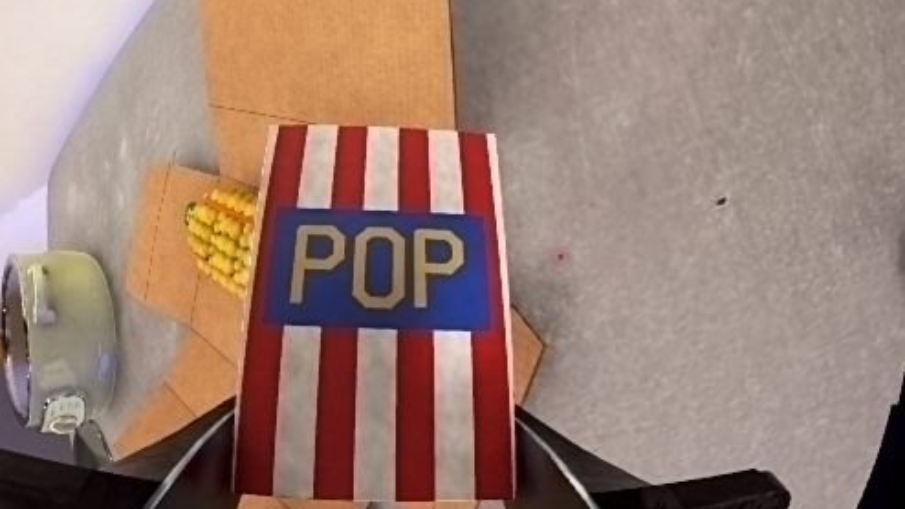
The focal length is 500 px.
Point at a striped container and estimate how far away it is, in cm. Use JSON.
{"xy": [341, 409], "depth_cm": 10.6}
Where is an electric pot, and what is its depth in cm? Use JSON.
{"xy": [65, 354], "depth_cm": 52.3}
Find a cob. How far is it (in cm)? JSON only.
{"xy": [229, 204], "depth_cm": 34.9}
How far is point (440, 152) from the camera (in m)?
0.136
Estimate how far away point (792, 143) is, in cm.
17.7
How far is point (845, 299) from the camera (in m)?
0.163
